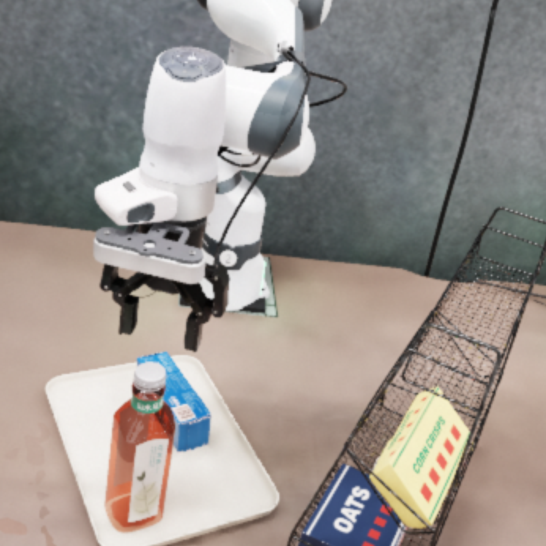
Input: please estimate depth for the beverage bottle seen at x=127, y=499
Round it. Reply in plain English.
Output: In camera coordinates, the beverage bottle seen at x=127, y=499 has a depth of 108cm.
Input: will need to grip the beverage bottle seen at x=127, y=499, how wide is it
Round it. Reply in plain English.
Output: The width of the beverage bottle seen at x=127, y=499 is 8cm.
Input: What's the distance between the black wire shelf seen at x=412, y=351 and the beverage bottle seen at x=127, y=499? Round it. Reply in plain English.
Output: The vector from the black wire shelf seen at x=412, y=351 to the beverage bottle seen at x=127, y=499 has a length of 46cm.
